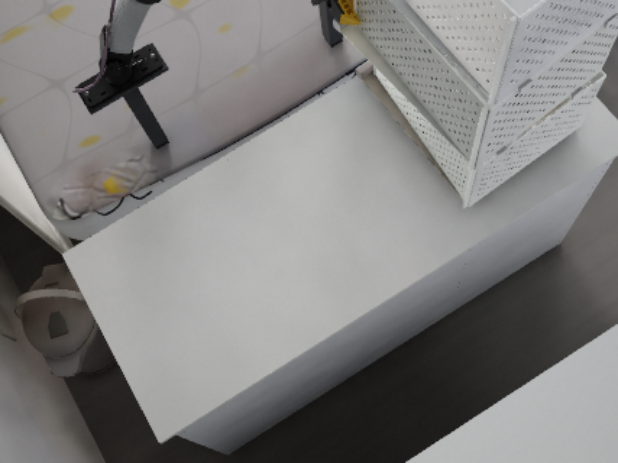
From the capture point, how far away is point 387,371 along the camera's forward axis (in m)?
2.401

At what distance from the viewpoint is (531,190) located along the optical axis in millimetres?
1804

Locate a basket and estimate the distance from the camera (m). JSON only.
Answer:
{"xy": [455, 109], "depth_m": 1.413}

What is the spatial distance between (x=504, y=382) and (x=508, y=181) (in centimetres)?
77.7

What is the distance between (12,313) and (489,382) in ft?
4.543

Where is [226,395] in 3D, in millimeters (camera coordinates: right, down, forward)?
(-172, 342, 1717)

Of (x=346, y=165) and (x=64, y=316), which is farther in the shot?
(x=64, y=316)

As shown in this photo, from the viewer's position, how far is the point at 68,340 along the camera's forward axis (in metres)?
2.197

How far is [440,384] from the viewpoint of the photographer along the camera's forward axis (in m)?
2.375

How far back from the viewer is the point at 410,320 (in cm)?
218.3

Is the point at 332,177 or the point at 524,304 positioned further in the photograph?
the point at 524,304

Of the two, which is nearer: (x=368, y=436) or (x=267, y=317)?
(x=267, y=317)

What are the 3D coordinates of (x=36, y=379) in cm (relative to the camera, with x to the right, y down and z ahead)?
(-73.6, 40.1, 222.4)

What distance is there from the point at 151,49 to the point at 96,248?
1.578 feet

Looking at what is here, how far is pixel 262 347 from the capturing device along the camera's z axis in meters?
1.743

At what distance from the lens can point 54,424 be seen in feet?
7.028

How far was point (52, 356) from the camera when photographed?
2.208m

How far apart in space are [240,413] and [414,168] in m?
0.710
